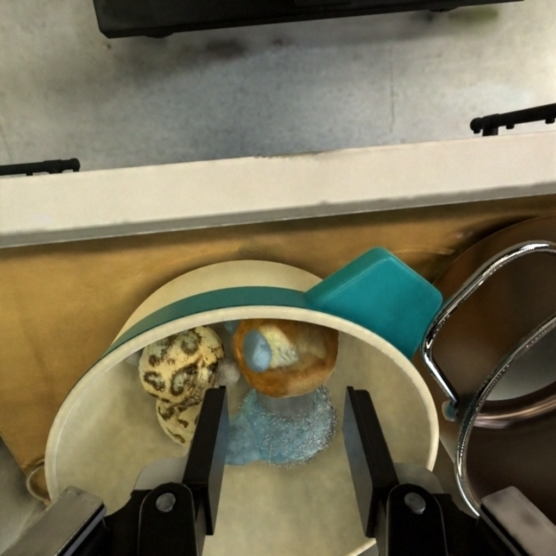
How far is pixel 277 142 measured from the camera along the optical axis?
2.002 ft

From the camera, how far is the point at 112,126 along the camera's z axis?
58.2 cm

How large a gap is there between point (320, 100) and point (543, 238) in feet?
1.771

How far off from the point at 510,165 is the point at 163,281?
12.4 cm

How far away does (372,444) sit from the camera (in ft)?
0.341

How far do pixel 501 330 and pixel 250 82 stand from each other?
57.7 cm

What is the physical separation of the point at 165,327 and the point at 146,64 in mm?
602

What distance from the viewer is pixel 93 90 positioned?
56.6cm

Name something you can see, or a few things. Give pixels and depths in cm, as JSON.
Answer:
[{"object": "blue-orange plush toy", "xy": [290, 432], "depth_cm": 14.4}]

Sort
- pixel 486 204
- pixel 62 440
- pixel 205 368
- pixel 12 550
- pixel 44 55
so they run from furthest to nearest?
pixel 44 55 > pixel 486 204 > pixel 205 368 > pixel 62 440 > pixel 12 550

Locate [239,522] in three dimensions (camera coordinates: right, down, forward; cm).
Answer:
(-1.7, 10.6, 16.1)

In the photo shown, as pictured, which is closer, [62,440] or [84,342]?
[62,440]

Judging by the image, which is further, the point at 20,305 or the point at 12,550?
the point at 20,305

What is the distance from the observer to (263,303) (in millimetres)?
98

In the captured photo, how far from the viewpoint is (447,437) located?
13.6cm

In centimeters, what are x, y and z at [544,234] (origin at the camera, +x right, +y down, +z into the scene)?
(9.6, -1.6, 13.4)

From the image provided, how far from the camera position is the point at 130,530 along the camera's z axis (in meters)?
0.085

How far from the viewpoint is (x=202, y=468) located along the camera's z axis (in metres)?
0.097
